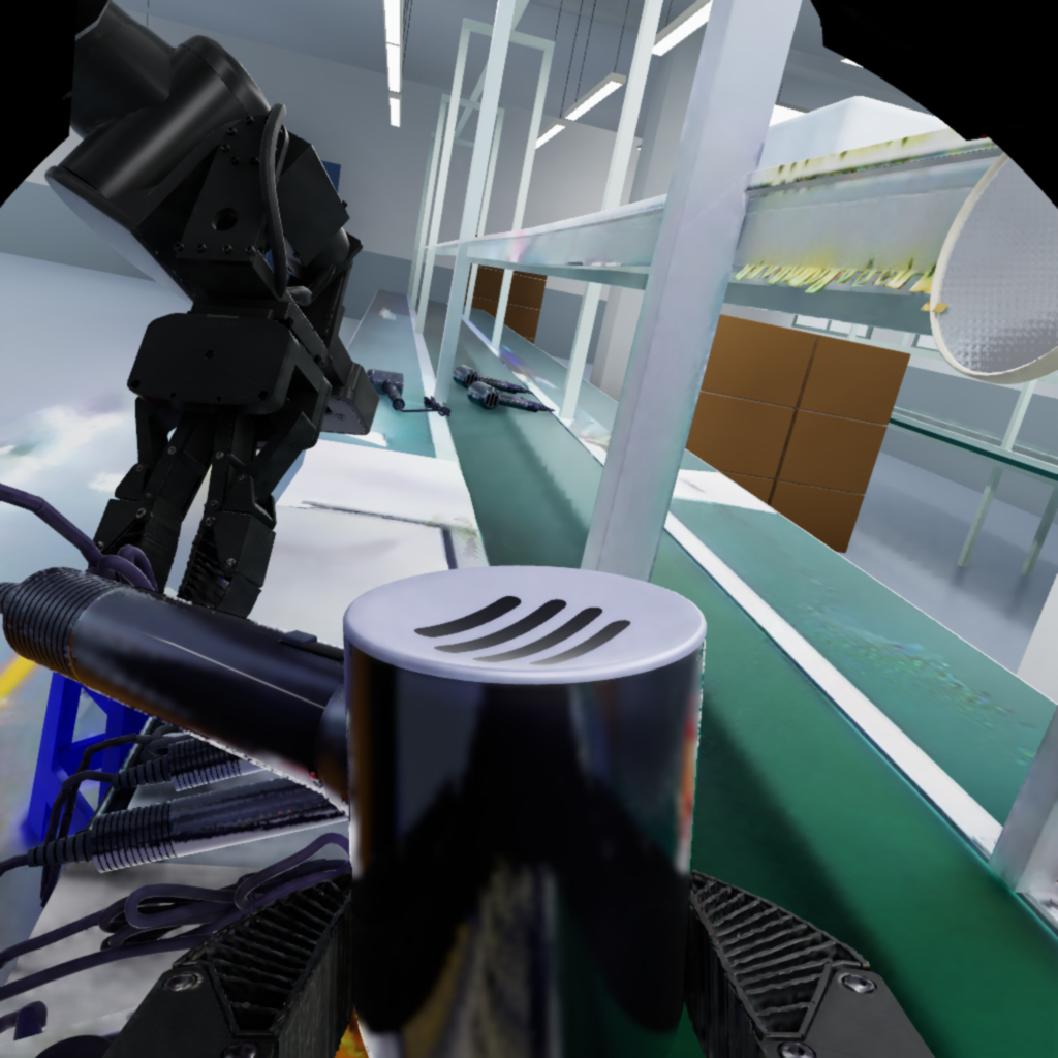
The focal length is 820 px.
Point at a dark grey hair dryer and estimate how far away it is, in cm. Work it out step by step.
Location: (190, 816)
Edges: (178, 797), (190, 854)
Span in the image = sqrt((190 - 178)^2 + (854 - 797)^2) = 58 px
Real span ≈ 3.4 cm
Depth = focal length * real span / span in the image = 820 * 3.4 / 58 = 48.1 cm
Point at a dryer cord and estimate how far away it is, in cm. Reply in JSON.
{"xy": [34, 946], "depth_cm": 41.5}
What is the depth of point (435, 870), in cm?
13.6
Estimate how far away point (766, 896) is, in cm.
60.0
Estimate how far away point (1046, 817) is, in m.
0.634
